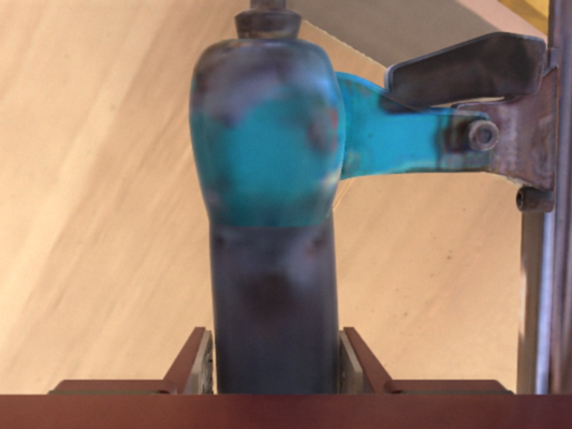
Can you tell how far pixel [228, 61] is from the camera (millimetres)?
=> 155 mm
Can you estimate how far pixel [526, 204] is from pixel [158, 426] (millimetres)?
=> 119 mm
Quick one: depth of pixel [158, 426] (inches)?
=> 4.1 in
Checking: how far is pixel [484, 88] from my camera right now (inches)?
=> 6.6 in
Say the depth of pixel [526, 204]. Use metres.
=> 0.173 m
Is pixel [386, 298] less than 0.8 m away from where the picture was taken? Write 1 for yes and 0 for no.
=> 1
